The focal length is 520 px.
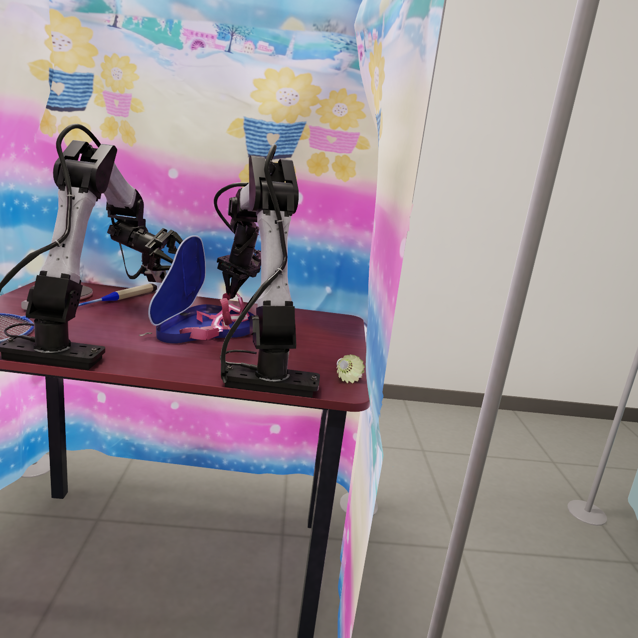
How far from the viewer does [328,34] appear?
130.4 cm

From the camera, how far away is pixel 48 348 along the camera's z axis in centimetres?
106.0

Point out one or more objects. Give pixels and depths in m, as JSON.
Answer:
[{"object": "pink ribbon", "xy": [230, 318], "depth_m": 1.385}, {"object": "shuttlecock", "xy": [357, 374], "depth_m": 1.171}, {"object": "badminton racket", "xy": [127, 294], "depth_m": 1.526}, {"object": "booth curtain", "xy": [405, 50], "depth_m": 0.864}]

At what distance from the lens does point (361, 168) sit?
59.99 inches

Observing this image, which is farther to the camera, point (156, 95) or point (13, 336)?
point (156, 95)

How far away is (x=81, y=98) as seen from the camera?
142.6cm

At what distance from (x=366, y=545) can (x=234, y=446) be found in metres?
0.913

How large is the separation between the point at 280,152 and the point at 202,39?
1.104ft

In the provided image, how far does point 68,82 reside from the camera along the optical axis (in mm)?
1403

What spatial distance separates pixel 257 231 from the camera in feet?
4.388

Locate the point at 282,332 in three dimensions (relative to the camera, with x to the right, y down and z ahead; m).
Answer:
(-0.073, 0.027, 1.051)

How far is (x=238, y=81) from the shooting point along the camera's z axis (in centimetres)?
135.3

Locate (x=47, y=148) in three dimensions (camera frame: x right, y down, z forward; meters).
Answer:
(-0.772, -0.485, 1.488)

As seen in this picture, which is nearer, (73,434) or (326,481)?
(326,481)

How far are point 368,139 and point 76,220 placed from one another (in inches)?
32.60

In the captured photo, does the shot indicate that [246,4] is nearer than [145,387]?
No

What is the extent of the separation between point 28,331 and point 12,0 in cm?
78.6

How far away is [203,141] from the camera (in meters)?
1.411
